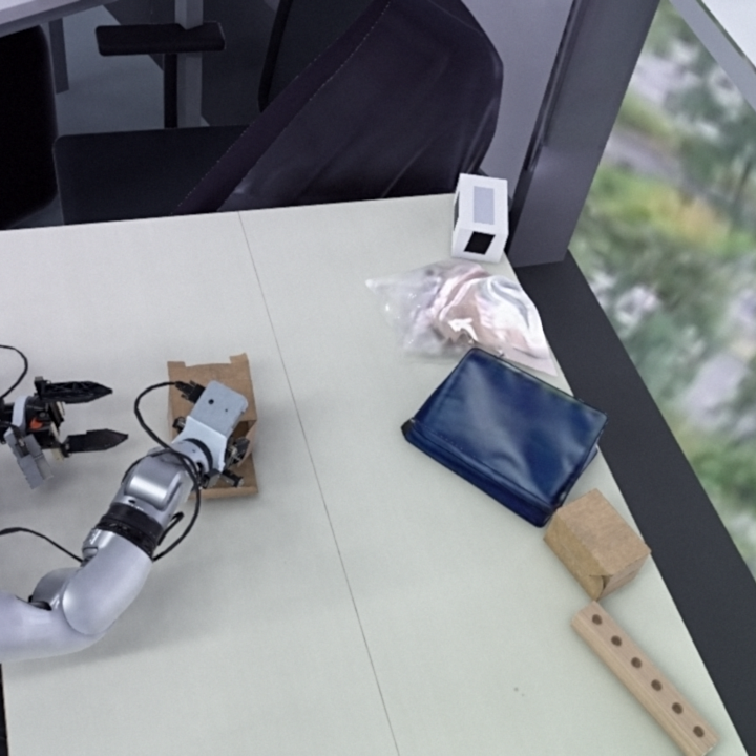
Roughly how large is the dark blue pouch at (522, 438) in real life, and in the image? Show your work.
True span ~ 21.7 cm
Edges: (441, 384), (579, 476)
Span in pixels = sqrt((579 - 441)**2 + (476 - 384)**2) = 166 px
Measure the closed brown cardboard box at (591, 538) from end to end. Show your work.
True span ~ 12.2 cm
Edges: (564, 505), (627, 582)
Span in pixels = sqrt((627 - 564)**2 + (582 - 505)**2) = 99 px
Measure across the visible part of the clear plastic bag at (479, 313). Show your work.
True span ~ 23.3 cm
Edges: (379, 305), (539, 319)
Span in pixels = sqrt((539 - 379)**2 + (319 - 305)**2) = 161 px
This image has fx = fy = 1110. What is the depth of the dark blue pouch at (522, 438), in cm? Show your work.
Depth = focal length * true span / span in pixels = 1110 * 21.7 / 166 = 145.1 cm
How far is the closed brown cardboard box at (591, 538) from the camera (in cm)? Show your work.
Depth = focal length * true span / span in pixels = 1110 * 12.2 / 99 = 136.8 cm
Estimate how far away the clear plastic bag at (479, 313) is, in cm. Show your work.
Depth = focal length * true span / span in pixels = 1110 * 23.3 / 161 = 160.6 cm
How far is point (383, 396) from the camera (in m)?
1.499
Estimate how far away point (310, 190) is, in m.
1.850
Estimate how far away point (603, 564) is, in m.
1.295
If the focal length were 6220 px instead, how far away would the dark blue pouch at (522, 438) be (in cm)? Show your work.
Depth = focal length * true span / span in pixels = 6220 * 21.7 / 166 = 813.1 cm
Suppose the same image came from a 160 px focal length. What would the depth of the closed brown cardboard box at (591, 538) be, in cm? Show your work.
Depth = focal length * true span / span in pixels = 160 * 12.2 / 99 = 19.7 cm
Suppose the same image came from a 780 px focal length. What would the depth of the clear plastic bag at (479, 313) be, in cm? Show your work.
Depth = focal length * true span / span in pixels = 780 * 23.3 / 161 = 112.9 cm
